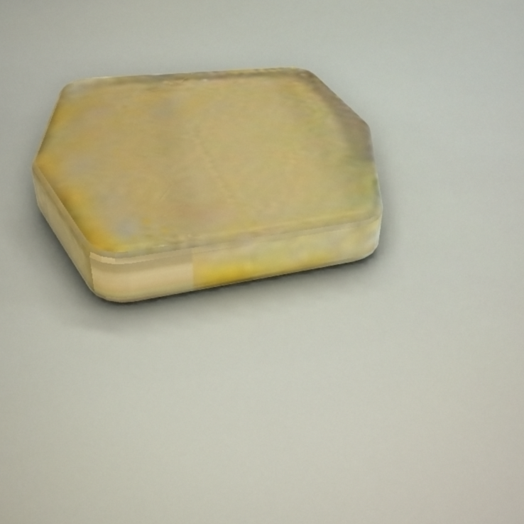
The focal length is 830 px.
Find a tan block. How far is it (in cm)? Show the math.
Pixel: (291, 164)
Endpoints: (37, 201), (373, 147)
Apparent size = √((373 − 37)² + (201 − 147)²) = 340 px
True size ≈ 6.7 cm
Depth = focal length × true size / apparent size = 830 × 6.7 / 340 = 16.4 cm
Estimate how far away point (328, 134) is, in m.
0.173
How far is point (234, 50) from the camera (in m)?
0.232
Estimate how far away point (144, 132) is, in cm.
16.9
